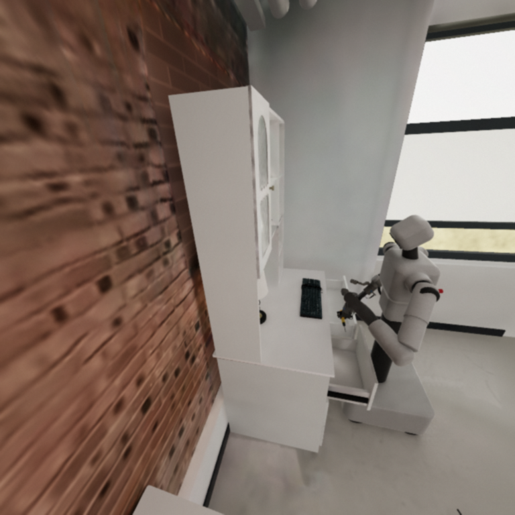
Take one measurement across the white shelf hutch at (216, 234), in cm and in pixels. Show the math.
Actual size ≈ 113.0 cm
Endpoints: (208, 90), (224, 357)
Size in the image = √((224 − 208)² + (357 − 90)²) = 267 px
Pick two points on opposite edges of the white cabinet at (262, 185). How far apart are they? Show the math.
Actual size ≈ 63.4 cm
Endpoints: (257, 91), (267, 260)
Size in the image = √((267 − 257)² + (260 − 91)²) = 169 px
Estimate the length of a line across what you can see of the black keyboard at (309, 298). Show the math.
Actual size ≈ 13.9 cm
Endpoints: (301, 298), (321, 299)
Size in the image = √((321 − 301)² + (299 − 298)²) = 20 px
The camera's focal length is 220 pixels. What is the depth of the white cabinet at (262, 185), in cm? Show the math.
Distance = focal length × actual size ÷ size in the image = 220 × 63.4 ÷ 169 = 82.5 cm
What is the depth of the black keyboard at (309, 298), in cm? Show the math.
Distance = focal length × actual size ÷ size in the image = 220 × 13.9 ÷ 20 = 152.9 cm
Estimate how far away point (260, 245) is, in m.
0.867
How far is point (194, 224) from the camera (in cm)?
84.8
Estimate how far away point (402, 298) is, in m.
1.121
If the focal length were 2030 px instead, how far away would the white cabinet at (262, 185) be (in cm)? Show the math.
Distance = focal length × actual size ÷ size in the image = 2030 × 63.4 ÷ 169 = 761.6 cm
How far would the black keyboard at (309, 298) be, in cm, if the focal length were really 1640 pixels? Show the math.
Distance = focal length × actual size ÷ size in the image = 1640 × 13.9 ÷ 20 = 1139.8 cm
